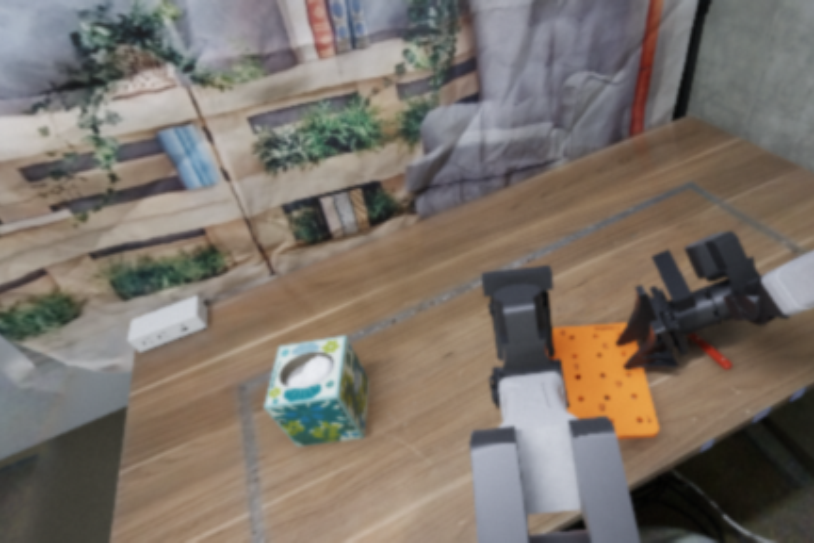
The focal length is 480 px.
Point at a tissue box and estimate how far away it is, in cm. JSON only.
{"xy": [302, 391], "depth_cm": 69.2}
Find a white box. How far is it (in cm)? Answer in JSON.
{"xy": [176, 315], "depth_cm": 98.5}
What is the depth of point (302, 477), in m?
0.733
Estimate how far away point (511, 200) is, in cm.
115.6
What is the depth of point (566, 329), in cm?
84.0
